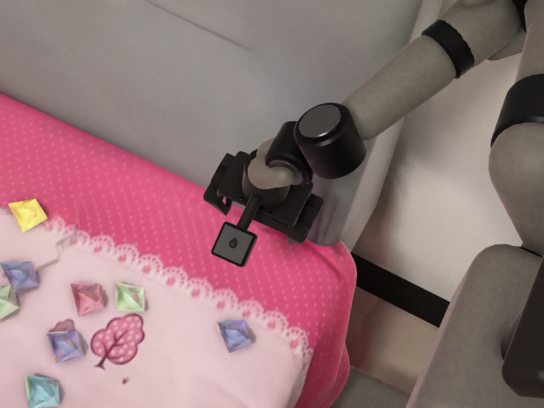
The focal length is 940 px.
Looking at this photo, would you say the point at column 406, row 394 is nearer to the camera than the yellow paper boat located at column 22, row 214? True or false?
False
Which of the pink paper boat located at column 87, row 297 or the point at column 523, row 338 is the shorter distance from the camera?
The point at column 523, row 338 is nearer.
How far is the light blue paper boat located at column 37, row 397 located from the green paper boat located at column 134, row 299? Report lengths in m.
The distance is about 0.18m.
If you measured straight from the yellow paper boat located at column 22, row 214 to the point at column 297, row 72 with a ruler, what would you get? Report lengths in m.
I'd say 0.46m.
